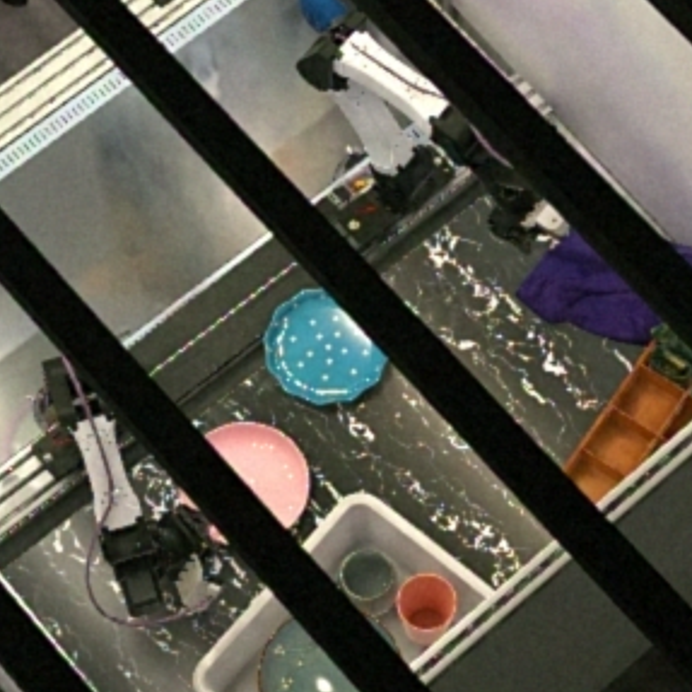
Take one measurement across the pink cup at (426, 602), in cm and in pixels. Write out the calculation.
Real size ≈ 11.1 cm
Opposite edges: (426, 574), (426, 646)
Size in pixels = 646 − 574 = 72 px
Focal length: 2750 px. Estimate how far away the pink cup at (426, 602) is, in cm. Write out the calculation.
Distance from the camera = focal length × real size ÷ size in pixels = 2750 × 11.1 ÷ 72 = 424.0 cm
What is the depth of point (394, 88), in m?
4.021
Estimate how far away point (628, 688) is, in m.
4.900
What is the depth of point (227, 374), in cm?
432.5
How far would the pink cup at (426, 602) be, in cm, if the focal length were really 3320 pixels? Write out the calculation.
Distance from the camera = focal length × real size ÷ size in pixels = 3320 × 11.1 ÷ 72 = 511.8 cm
